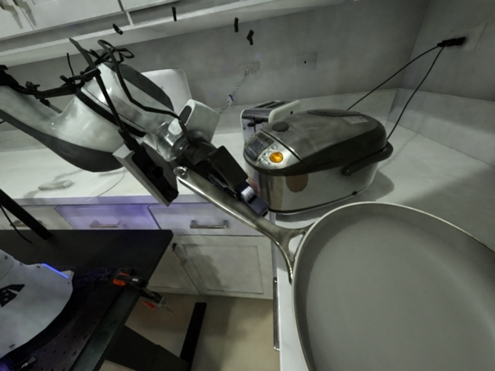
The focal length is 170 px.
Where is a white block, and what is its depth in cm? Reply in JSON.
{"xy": [50, 187], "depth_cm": 69.2}
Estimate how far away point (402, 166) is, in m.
0.542
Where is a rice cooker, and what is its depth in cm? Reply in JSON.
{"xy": [288, 152], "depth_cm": 31.6}
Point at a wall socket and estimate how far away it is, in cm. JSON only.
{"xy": [468, 45], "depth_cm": 55.9}
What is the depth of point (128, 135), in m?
0.205
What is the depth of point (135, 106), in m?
0.253
